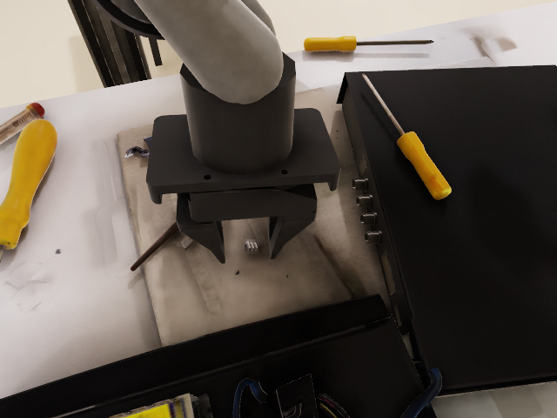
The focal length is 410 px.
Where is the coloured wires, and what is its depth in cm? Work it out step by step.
Location: (302, 401)
Opposite edges: (278, 401), (314, 395)
Span in pixels = sqrt((314 - 278)**2 + (401 - 395)**2) = 36 px
Physical span ~ 2.0 cm
Distance = focal length * physical span / span in pixels = 410 * 2.0 / 36 = 22.8 cm
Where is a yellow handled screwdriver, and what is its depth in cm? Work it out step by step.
Location: (314, 43)
Opposite edges: (303, 43), (427, 43)
Span in pixels = 427 - 303 = 124 px
Physical span ~ 13.7 cm
Distance = focal length * physical span / span in pixels = 410 * 13.7 / 124 = 45.3 cm
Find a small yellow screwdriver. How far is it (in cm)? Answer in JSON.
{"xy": [421, 165], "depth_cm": 29.9}
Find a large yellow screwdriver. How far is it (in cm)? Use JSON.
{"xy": [32, 161], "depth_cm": 32.7}
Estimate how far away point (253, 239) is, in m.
0.315
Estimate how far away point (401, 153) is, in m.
0.317
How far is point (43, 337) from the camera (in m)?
0.284
